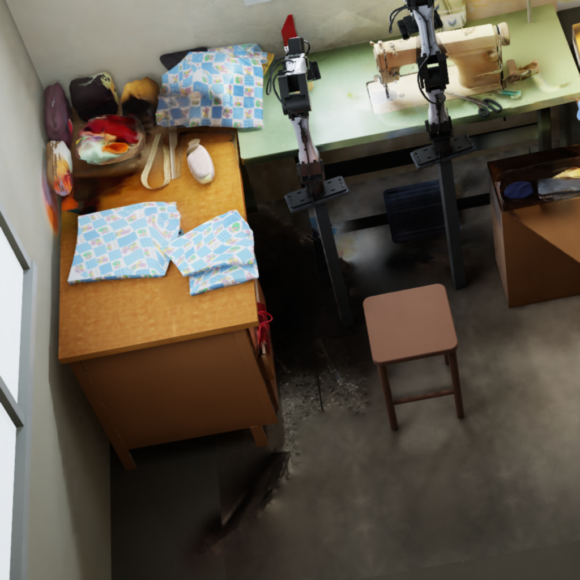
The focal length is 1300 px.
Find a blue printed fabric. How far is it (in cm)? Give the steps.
Pixel: (217, 241)
Edges: (179, 269), (252, 230)
Size in pixels = sqrt((252 - 179)^2 + (269 - 230)^2) = 83 px
Physical size ≈ 27.5 cm
Depth = focal length * physical size / size in pixels = 1300 * 27.5 / 83 = 430.7 cm
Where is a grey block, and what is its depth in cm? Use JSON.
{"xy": [565, 186], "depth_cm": 454.9}
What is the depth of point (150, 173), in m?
4.677
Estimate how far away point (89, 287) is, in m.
4.378
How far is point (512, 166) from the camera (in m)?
4.710
